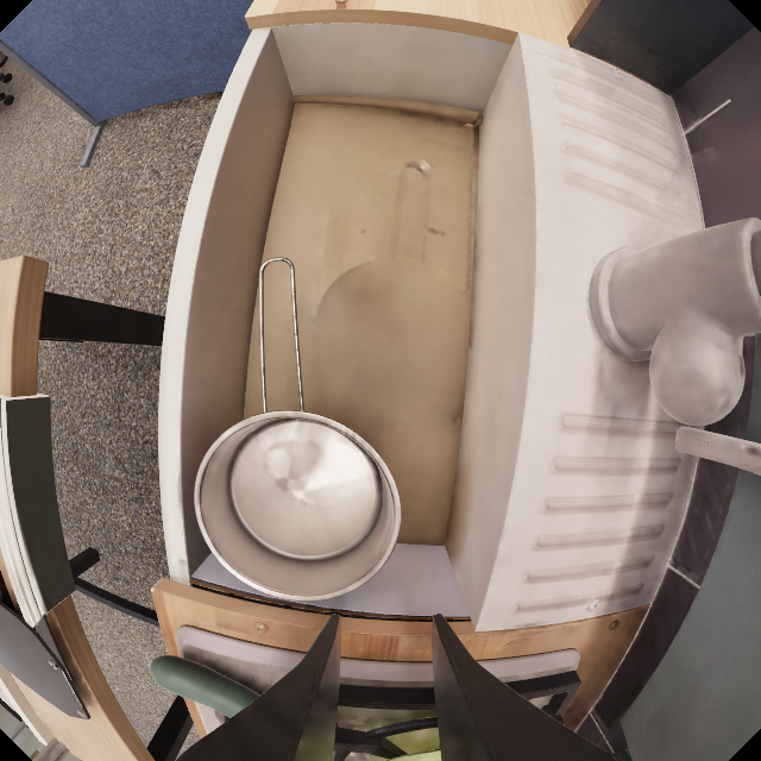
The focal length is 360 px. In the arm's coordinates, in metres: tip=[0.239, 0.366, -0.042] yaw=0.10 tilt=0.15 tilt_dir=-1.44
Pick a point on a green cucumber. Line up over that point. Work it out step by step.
Green cucumber: pixel (217, 687)
Going straight down, the gripper lands at: (384, 553)
Gap right in the picture ≈ -0.076 m
Gap up in the picture ≈ -0.060 m
Picture right, in the arm's axes = (cos(yaw), sin(yaw)) = (cos(0.10), sin(0.10)) = (0.995, 0.100)
Picture up, in the arm's axes = (-sin(yaw), cos(yaw)) = (-0.100, 0.995)
Move = gap right × picture right + gap up × picture up = -0.076 × (0.995, 0.100) + (-0.060) × (-0.100, 0.995) = (-0.070, -0.067) m
New position = tip + move = (0.239, 0.366) + (-0.070, -0.067) = (0.169, 0.299) m
Distance to move = √((-0.070)² + (-0.067)²) = 0.097 m
Lined up already (within 0.02 m)? 0.097 ≥ 0.02, so no
